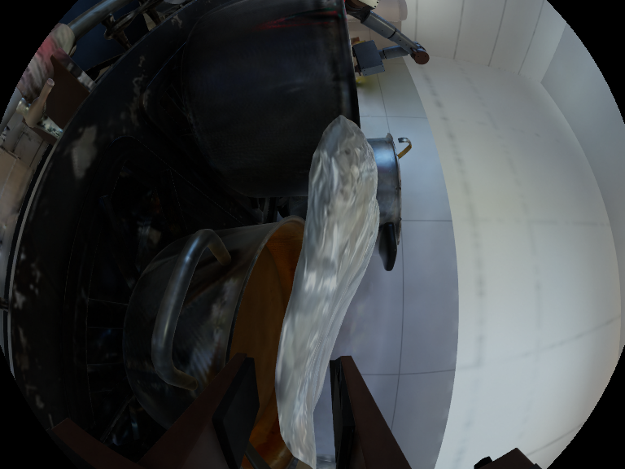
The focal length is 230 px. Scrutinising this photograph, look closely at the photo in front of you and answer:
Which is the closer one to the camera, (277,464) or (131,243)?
(277,464)

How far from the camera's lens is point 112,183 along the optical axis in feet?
0.427

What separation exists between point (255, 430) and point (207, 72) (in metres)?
0.386

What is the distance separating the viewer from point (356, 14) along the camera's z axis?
45.3cm

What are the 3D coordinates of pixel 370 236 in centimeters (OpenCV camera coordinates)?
(7.1, 0.2, 27.3)

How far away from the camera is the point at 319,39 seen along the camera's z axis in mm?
131

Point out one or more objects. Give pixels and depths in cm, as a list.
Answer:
- black metal stove (95, 209): 11.6 cm
- crumpled foil cover (322, 287): 9.2 cm

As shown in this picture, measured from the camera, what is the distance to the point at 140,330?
11.1cm

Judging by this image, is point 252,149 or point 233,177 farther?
point 233,177

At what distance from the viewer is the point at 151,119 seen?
0.161m

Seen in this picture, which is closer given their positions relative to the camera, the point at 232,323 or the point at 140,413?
the point at 232,323

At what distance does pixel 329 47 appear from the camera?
133mm

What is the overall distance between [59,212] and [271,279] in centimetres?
24.5

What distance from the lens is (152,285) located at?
0.426 ft

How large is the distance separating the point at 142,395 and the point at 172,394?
49 mm

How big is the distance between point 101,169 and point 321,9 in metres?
0.215

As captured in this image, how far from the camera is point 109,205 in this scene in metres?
0.120

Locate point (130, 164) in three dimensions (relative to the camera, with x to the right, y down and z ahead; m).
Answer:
(-0.160, -0.062, 0.149)
